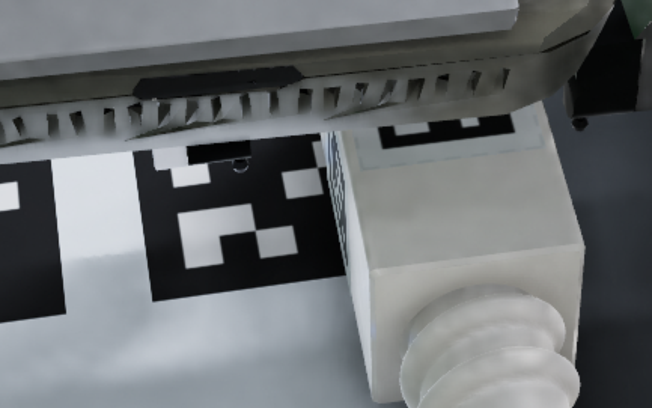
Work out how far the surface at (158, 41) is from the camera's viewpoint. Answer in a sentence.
The picture puts the surface at (158, 41) at a depth of 21.8cm.
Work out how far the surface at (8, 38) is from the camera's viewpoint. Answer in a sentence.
The picture puts the surface at (8, 38) at a depth of 21.8cm.
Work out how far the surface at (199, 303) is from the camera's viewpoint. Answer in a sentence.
The picture puts the surface at (199, 303) at a depth of 33.2cm.
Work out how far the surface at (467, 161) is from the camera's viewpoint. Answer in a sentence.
The picture puts the surface at (467, 161) at a depth of 31.0cm.
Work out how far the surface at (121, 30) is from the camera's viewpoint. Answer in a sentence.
The picture puts the surface at (121, 30) at a depth of 21.9cm.
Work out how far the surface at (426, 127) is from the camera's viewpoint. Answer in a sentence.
The picture puts the surface at (426, 127) at a depth of 31.5cm.
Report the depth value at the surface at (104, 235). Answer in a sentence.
The depth at the surface at (104, 235) is 34.3cm.
